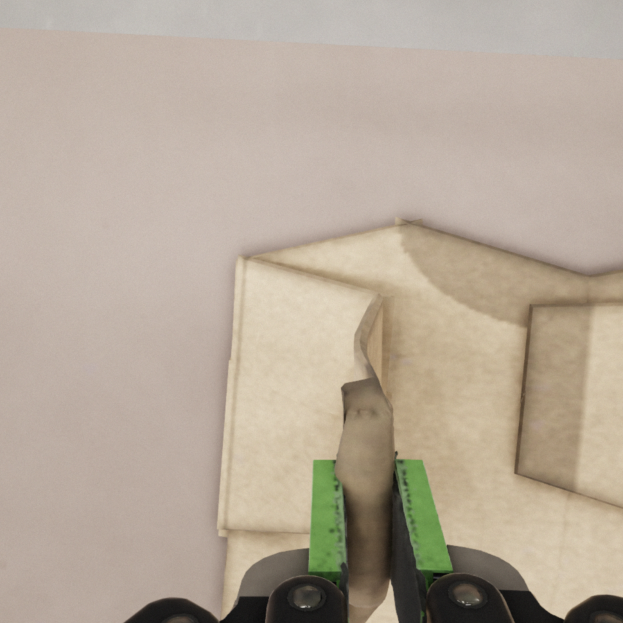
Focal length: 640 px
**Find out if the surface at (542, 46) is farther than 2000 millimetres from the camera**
Nope

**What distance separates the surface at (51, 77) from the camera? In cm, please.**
30.5

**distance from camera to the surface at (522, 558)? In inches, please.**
10.3

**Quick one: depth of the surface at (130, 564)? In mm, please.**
308

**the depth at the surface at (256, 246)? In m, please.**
0.286

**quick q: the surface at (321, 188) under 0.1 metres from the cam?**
Nope

